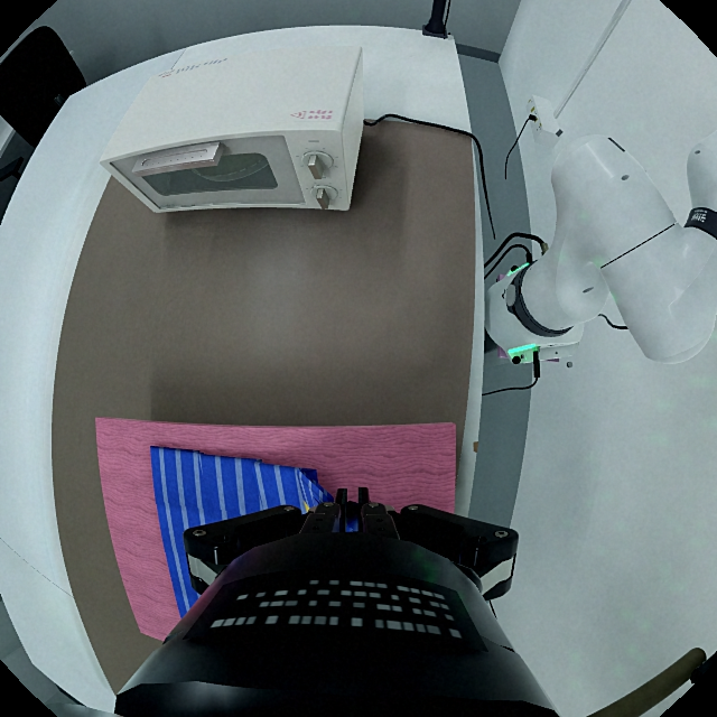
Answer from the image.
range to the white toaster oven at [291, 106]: 28.7 centimetres
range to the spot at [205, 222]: 48.7 centimetres
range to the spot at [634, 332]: 24.0 centimetres
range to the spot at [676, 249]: 17.2 centimetres
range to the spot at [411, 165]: 48.8 centimetres
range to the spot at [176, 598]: 31.4 centimetres
